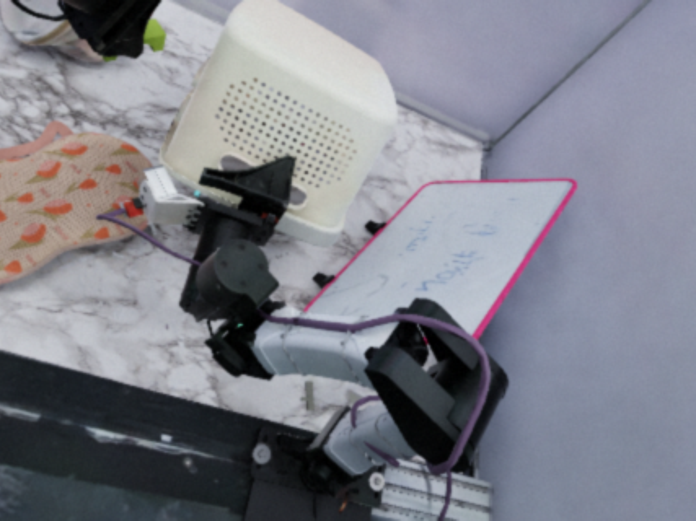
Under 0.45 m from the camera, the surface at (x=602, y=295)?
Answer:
Nope
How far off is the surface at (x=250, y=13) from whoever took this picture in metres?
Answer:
I'd say 0.736 m.
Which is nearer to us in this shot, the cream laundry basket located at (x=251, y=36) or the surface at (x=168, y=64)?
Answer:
the cream laundry basket located at (x=251, y=36)
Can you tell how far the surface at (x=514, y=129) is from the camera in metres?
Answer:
Its depth is about 1.268 m.
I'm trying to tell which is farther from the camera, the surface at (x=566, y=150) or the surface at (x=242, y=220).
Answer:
The surface at (x=566, y=150), it's more distant.
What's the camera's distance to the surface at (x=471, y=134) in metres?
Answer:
1.313 m or so.
